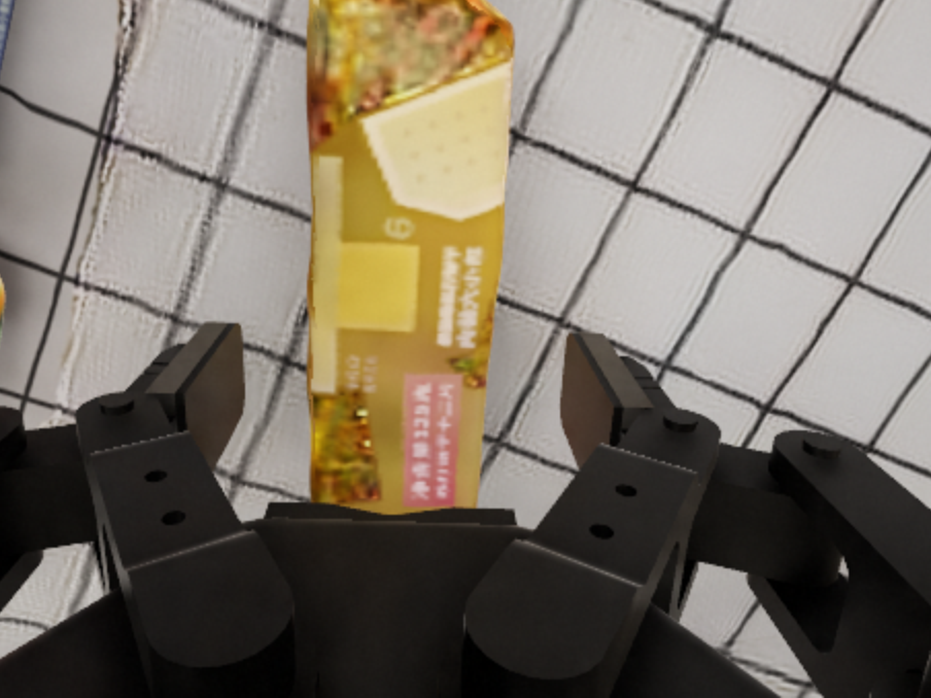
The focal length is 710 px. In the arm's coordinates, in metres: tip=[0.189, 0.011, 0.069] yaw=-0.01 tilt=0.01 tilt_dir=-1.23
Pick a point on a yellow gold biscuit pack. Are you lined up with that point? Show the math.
Yellow gold biscuit pack: at (421, 99)
Spot straight below the gripper: (404, 336)
Gap right in the image ≈ 0.002 m
Gap up in the image ≈ 0.056 m
Image right, in the arm's axes = (cos(yaw), sin(yaw)) = (cos(-0.01), sin(-0.01)) = (1.000, -0.010)
Image up, in the arm's axes = (-sin(yaw), cos(yaw)) = (0.010, 1.000)
Move = gap right × image right + gap up × image up = 0.002 × (1.000, -0.010) + 0.056 × (0.010, 1.000) = (0.003, 0.056) m
New position = tip + move = (0.189, 0.011) + (0.003, 0.056) = (0.192, 0.067) m
Length of the move = √(0.003² + 0.056²) = 0.056 m
Lined up (within 0.02 m)? 0.056 ≥ 0.02, so no
